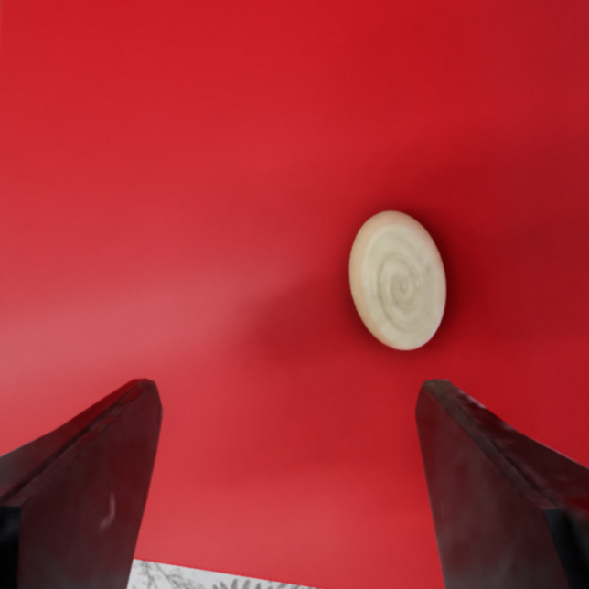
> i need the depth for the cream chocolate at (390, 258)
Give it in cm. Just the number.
17.1
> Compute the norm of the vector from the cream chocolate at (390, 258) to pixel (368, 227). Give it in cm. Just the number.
1.2
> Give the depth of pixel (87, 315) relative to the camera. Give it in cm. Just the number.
19.2
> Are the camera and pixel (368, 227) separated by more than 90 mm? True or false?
true
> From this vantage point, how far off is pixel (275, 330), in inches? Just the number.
7.4
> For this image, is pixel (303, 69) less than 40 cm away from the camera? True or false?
true
